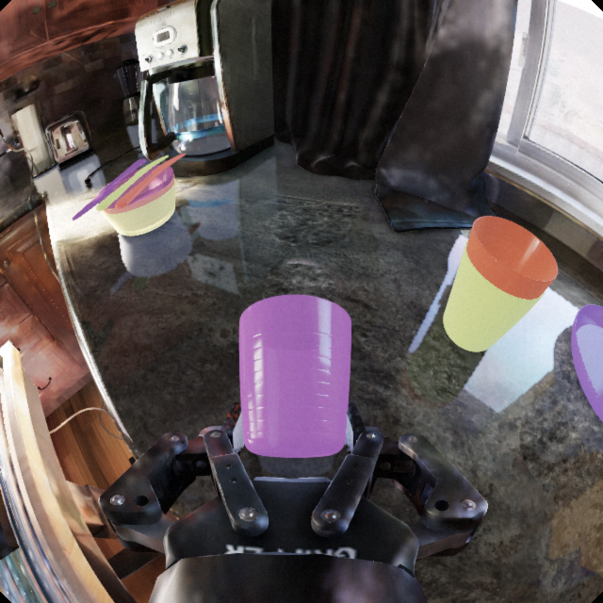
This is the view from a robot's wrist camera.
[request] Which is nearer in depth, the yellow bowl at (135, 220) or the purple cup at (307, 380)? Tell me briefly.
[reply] The purple cup is closest.
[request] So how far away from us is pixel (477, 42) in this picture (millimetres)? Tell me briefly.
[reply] It's 215 mm away.
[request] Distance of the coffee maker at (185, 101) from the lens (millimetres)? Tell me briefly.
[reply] It's 398 mm away.
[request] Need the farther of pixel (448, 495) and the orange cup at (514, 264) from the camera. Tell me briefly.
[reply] The orange cup at (514, 264).
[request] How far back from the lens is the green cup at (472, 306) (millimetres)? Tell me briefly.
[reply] The green cup at (472, 306) sits about 192 mm away.
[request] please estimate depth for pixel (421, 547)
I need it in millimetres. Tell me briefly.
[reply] The camera is 65 mm from pixel (421, 547).
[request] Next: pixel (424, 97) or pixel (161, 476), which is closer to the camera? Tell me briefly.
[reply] Pixel (161, 476) is the nearer one.
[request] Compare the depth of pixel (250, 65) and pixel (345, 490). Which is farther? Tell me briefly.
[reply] My answer is pixel (250, 65).
